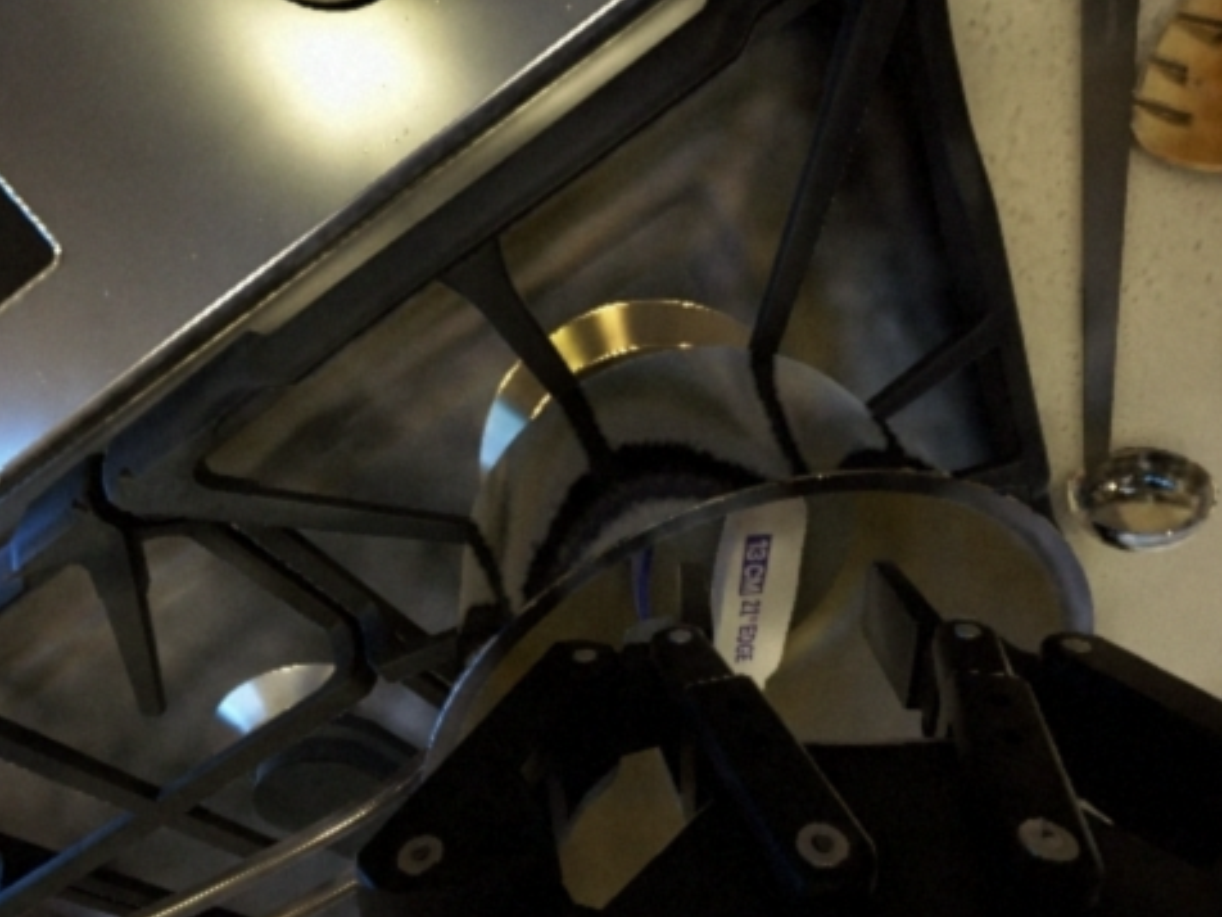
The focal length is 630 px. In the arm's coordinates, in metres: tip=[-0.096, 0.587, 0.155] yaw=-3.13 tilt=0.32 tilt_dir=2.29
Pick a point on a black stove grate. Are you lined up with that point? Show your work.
Black stove grate: at (145, 468)
Spot straight below the gripper: (716, 482)
Error right in the picture ≈ -0.171 m
Error up in the picture ≈ 0.025 m
Picture right, in the arm's axes = (cos(yaw), sin(yaw)) = (cos(-3.13), sin(-3.13)) = (-1.000, -0.012)
Picture up, in the arm's axes = (-sin(yaw), cos(yaw)) = (0.012, -1.000)
Move = error right * picture right + error up * picture up = -0.171 * (-1.000, -0.012) + 0.025 * (0.012, -1.000) = (0.171, -0.023) m
Target = tip + move = (-0.096, 0.587) + (0.171, -0.023) = (0.075, 0.564) m
Length of the move = sqrt(0.171^2 + (-0.023)^2) = 0.173 m
Lined up (within 0.02 m)? 0.173 >= 0.02, so no
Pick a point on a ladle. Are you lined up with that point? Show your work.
Ladle: at (1148, 509)
Spot straight below the gripper: (716, 482)
Error right in the picture ≈ 0.239 m
Error up in the picture ≈ -0.063 m
Picture right, in the arm's axes = (cos(yaw), sin(yaw)) = (cos(-3.13), sin(-3.13)) = (-1.000, -0.012)
Picture up, in the arm's axes = (-sin(yaw), cos(yaw)) = (0.012, -1.000)
Move = error right * picture right + error up * picture up = 0.239 * (-1.000, -0.012) + (-0.063) * (0.012, -1.000) = (-0.240, 0.060) m
Target = tip + move = (-0.096, 0.587) + (-0.240, 0.060) = (-0.336, 0.647) m
Length of the move = sqrt((-0.240)^2 + 0.060^2) = 0.247 m
Lined up (within 0.02 m)? 0.247 >= 0.02, so no
